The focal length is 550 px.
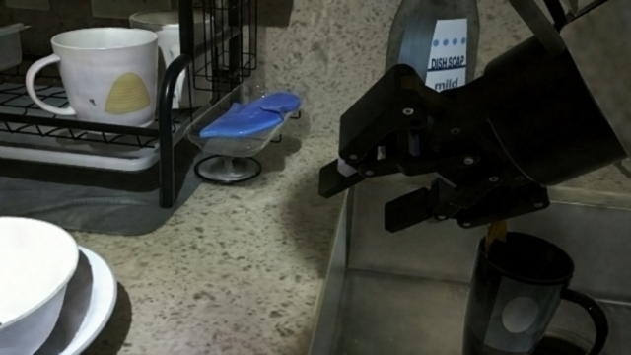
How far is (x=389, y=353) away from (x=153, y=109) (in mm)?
384

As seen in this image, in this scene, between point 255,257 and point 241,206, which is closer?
point 255,257

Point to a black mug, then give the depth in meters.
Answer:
[523,308], 0.501 meters

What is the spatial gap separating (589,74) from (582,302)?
1.178 feet

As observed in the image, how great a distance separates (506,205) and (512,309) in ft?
0.647

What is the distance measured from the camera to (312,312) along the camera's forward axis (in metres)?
0.446

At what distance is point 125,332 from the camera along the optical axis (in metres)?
0.417

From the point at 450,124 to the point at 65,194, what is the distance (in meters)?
0.453

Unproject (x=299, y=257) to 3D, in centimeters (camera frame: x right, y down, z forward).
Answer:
(-1.5, 7.5, 51.5)

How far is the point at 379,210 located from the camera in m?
0.718

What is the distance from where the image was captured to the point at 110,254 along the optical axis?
1.666 feet

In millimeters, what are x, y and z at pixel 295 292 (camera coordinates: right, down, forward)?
(-17, 97, 468)

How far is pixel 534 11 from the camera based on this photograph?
23.2cm

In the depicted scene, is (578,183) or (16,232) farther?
(578,183)

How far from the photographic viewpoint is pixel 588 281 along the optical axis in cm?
70.9

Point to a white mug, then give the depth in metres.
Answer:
[113, 92], 0.576 metres

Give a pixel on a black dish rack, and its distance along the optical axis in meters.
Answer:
(209, 43), 0.636 meters

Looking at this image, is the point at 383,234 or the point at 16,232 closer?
the point at 16,232

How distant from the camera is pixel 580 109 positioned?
0.795 ft

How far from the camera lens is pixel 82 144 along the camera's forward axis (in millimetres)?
654
